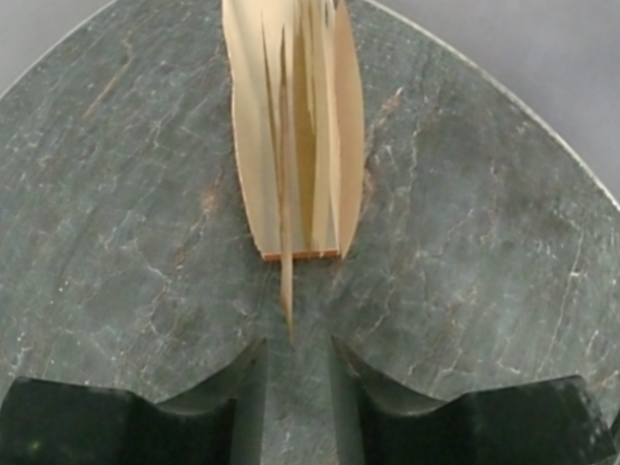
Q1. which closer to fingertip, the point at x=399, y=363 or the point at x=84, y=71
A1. the point at x=399, y=363

